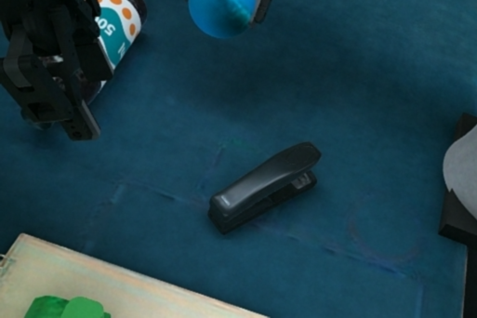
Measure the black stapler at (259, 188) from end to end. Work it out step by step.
Actual size ≈ 12.1 cm
Edges: (208, 216), (320, 157)
Size in pixels = √((320 − 208)² + (216 − 157)²) = 127 px
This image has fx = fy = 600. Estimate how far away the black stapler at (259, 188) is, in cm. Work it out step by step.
Distance from the camera = focal length × actual size ÷ size in pixels = 600 × 12.1 ÷ 127 = 57.2 cm
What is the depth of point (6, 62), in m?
0.351
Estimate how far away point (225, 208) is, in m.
0.537
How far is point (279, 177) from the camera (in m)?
0.555
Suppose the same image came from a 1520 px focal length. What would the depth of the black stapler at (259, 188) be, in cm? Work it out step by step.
Distance from the camera = focal length × actual size ÷ size in pixels = 1520 × 12.1 ÷ 127 = 144.8 cm
